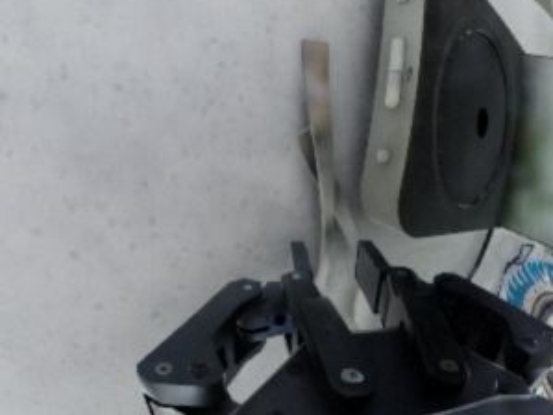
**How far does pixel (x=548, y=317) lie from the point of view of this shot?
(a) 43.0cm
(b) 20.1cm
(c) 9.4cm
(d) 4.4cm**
a

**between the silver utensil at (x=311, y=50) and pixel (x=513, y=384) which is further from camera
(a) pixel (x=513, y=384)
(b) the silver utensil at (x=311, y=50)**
b

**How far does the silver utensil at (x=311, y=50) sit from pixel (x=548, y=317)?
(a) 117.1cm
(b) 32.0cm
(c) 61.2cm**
c

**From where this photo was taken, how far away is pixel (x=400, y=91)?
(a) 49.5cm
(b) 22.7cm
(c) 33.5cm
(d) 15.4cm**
d

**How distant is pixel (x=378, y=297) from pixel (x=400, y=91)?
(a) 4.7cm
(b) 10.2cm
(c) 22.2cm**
b

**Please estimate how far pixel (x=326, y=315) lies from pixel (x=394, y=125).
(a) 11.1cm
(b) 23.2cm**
a

